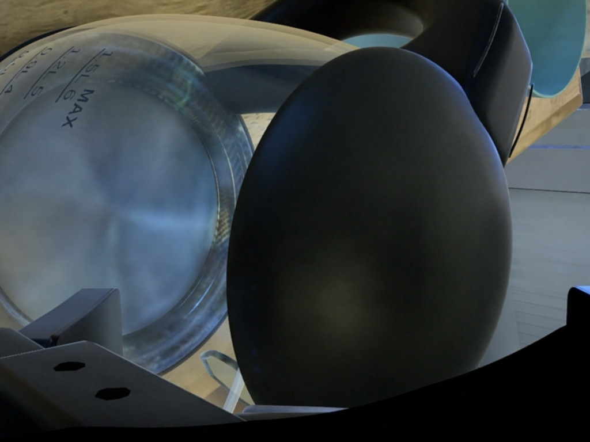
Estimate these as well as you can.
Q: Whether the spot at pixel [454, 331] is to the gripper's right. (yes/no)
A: yes
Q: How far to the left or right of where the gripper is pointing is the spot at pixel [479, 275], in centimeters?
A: That's 3.9 cm right.
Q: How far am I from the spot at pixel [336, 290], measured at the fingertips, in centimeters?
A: approx 0.8 cm
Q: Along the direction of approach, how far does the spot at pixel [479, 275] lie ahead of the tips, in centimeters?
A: Around 3.3 cm forward.
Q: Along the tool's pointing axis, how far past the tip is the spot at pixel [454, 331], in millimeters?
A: About 27 mm along the axis.
